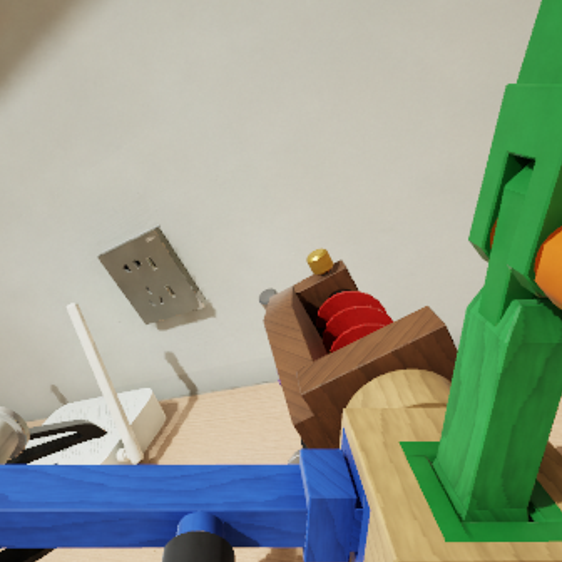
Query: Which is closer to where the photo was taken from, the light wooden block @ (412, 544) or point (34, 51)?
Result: light wooden block @ (412, 544)
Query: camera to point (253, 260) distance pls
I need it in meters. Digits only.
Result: 0.424
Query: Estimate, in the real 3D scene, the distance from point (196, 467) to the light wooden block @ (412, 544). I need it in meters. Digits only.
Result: 0.045
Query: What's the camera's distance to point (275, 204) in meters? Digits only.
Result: 0.389
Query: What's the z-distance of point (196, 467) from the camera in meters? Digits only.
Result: 0.099
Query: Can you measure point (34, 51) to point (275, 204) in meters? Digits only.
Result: 0.225
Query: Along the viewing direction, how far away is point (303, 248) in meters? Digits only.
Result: 0.401
